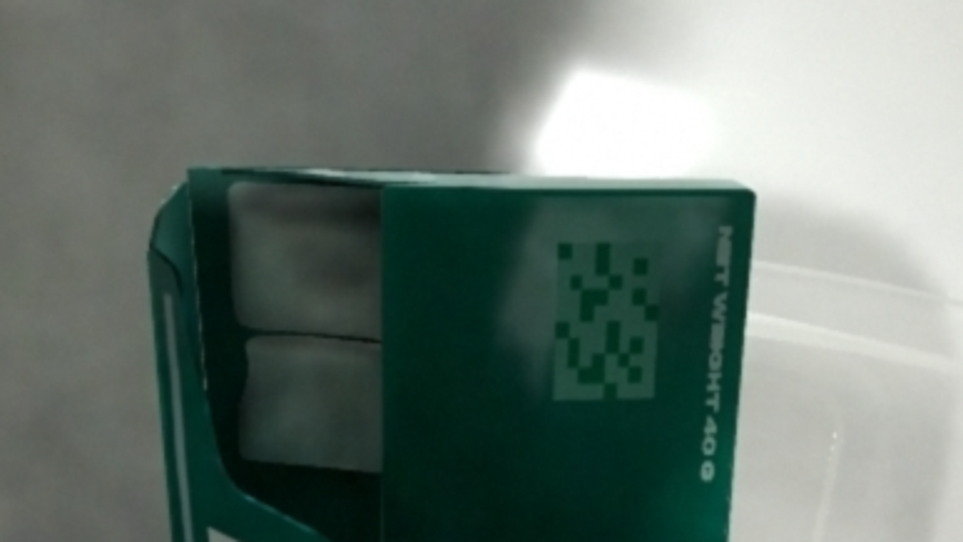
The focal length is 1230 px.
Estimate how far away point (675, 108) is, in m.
0.222
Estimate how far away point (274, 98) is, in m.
0.220
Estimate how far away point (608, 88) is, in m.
0.220
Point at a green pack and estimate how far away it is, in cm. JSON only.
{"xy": [389, 500], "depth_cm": 11.8}
